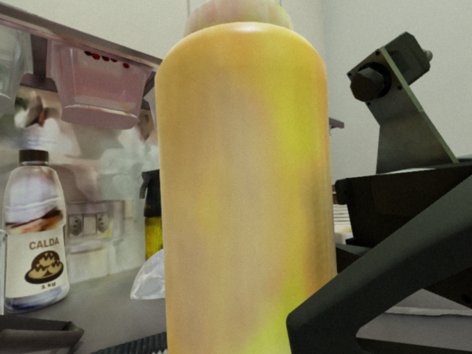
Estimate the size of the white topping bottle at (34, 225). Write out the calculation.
True size ≈ 21.9 cm
Endpoints: (34, 165), (36, 308)
Size in pixels = √((36 − 34)² + (308 − 165)²) = 143 px
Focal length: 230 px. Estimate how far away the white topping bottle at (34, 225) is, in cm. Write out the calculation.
Depth = focal length × true size ÷ size in pixels = 230 × 21.9 ÷ 143 = 35.2 cm
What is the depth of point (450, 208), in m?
0.06
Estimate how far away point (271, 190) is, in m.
0.08
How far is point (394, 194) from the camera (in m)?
0.11
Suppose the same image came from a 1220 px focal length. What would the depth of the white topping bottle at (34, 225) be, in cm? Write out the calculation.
Depth = focal length × true size ÷ size in pixels = 1220 × 21.9 ÷ 143 = 186.8 cm
